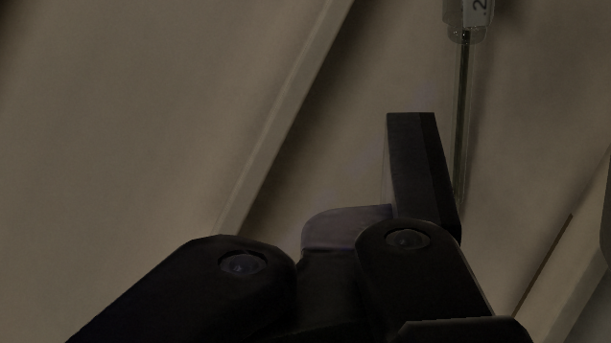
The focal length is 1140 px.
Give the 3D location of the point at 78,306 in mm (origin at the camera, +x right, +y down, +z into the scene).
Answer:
(-65, 39, 333)

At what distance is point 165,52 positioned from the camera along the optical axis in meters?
0.309

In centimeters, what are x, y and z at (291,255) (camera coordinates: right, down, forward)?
(-0.4, 2.4, 32.9)

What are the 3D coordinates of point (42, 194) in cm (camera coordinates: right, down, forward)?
(-7.3, 0.6, 32.2)

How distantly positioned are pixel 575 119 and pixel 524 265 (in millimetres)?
46

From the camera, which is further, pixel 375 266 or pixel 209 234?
pixel 209 234

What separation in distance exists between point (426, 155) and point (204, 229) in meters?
0.178

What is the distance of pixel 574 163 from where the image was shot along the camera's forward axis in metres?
0.321

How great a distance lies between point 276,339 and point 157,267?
1.5cm

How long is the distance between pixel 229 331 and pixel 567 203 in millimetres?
226

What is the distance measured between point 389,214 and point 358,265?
0.070 ft

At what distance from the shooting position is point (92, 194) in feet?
1.058

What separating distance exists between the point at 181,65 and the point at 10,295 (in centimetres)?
8.5

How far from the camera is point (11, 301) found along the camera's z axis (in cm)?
33.3

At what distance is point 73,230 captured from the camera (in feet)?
1.069

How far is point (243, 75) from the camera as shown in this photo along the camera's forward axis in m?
0.312

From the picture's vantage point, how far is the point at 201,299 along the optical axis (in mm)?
116

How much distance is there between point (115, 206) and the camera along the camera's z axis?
32.4 cm

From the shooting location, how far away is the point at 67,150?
1.044 ft
